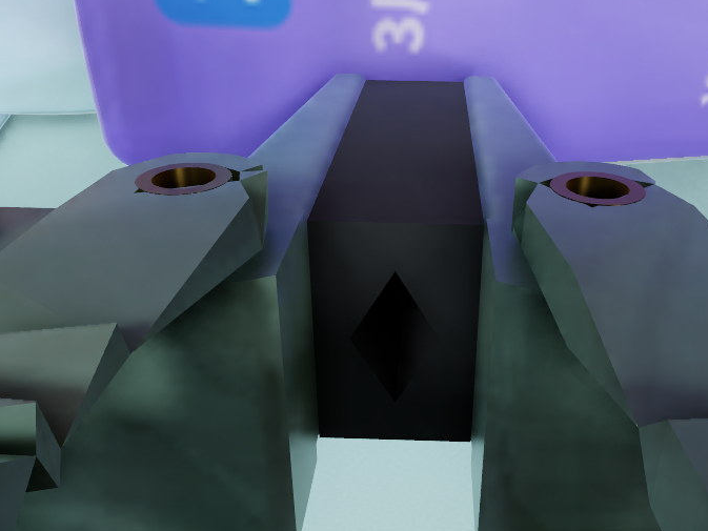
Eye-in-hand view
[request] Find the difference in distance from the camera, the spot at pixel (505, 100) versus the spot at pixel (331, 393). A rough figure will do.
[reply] By about 2 centimetres.
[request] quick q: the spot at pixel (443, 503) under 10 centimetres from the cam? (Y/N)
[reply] N
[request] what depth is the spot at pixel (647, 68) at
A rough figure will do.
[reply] Somewhere near 10 centimetres.
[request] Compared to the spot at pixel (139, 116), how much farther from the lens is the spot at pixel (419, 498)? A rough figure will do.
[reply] Roughly 13 centimetres farther from the camera.
